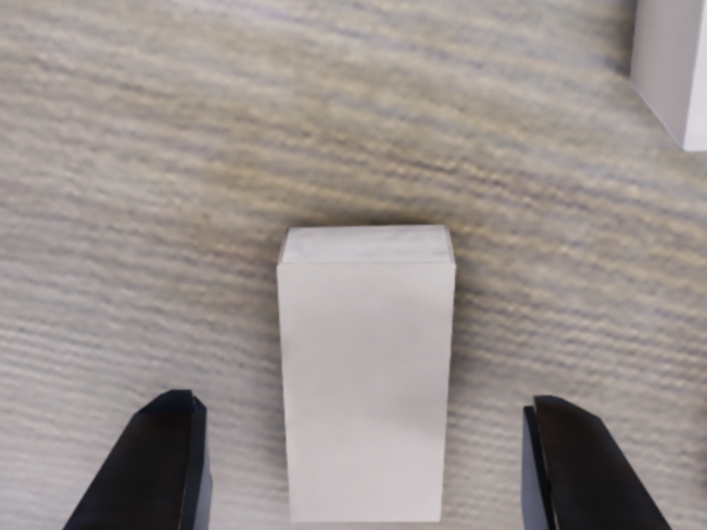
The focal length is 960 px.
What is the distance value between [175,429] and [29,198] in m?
0.05

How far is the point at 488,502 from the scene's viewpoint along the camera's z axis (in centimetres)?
21.2

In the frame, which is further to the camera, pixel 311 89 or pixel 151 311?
pixel 151 311

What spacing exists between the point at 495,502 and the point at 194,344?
0.07 metres

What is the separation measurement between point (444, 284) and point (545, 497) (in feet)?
0.13

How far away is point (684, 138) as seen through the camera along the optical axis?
137 millimetres

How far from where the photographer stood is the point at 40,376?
19.5cm

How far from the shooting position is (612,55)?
0.16 meters

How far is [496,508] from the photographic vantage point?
0.697ft

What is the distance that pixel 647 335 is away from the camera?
19.0cm

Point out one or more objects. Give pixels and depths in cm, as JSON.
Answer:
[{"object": "flat block", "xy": [353, 423], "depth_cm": 18.2}]

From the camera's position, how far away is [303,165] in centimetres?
17.2

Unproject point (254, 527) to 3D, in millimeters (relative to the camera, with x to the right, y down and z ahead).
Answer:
(-22, 59, 215)

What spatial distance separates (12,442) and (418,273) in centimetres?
9.8

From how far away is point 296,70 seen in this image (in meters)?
0.16

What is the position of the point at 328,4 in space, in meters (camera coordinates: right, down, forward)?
(-0.004, -0.043, 0.158)

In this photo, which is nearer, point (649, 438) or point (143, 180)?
point (143, 180)

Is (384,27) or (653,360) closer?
(384,27)
